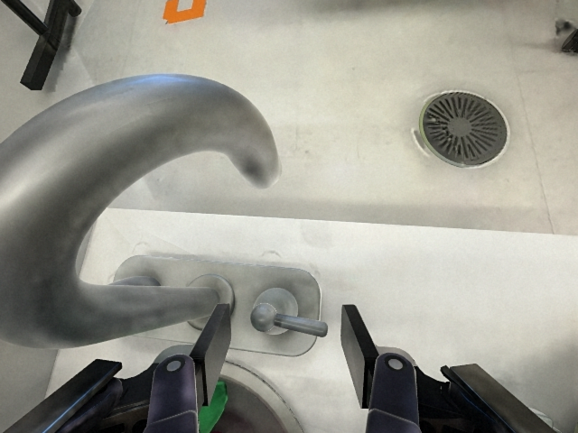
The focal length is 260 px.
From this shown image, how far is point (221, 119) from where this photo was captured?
6.6 cm

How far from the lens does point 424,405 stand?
0.07 m

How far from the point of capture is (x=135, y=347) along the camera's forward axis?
7.66 inches

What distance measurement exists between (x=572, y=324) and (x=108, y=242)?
0.35 metres

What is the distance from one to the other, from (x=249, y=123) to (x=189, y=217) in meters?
0.16

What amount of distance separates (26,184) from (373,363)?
103 mm

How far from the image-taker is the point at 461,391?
73mm

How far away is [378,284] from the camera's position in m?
0.19

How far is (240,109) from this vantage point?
0.07 metres

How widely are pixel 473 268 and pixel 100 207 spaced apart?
21.8 cm

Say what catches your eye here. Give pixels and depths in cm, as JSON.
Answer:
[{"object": "tap spout", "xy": [104, 136], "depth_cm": 4.8}, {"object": "tap knob", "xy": [282, 303], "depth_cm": 14.7}]

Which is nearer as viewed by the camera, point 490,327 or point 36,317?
point 36,317

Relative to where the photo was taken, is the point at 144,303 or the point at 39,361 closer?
the point at 144,303

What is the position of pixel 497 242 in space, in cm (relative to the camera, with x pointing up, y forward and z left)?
(-1.9, 18.5, -15.1)

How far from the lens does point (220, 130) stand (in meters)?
0.07

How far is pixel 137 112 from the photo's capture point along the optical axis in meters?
0.05

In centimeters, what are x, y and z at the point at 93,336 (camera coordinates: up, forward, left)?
(-3.7, 7.9, 6.1)

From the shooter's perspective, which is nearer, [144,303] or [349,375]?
[144,303]
